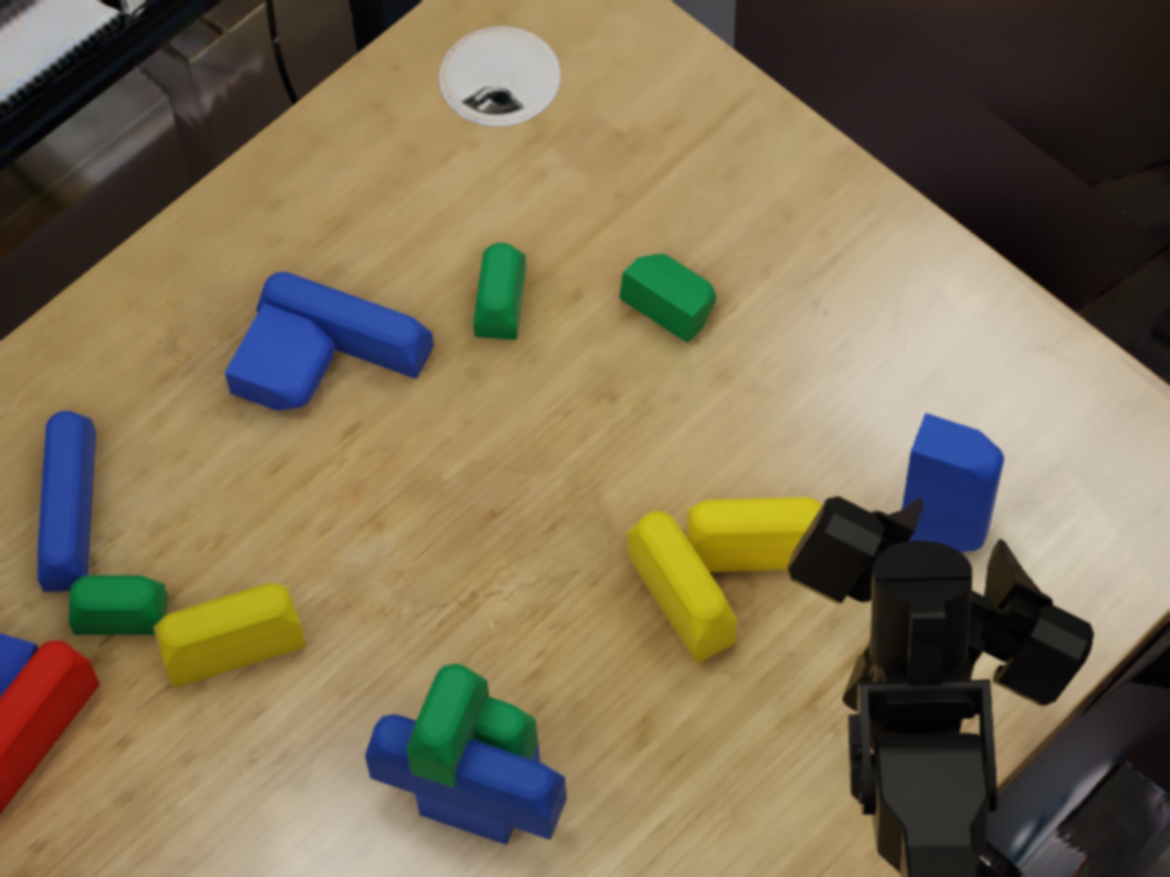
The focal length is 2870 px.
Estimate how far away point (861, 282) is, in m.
2.128
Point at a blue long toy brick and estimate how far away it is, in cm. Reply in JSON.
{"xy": [70, 497], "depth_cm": 201.4}
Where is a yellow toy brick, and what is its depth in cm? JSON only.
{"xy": [258, 612], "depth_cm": 194.6}
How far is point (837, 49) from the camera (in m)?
3.156
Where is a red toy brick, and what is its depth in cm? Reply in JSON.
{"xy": [29, 739], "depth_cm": 192.7}
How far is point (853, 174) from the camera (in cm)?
217.4
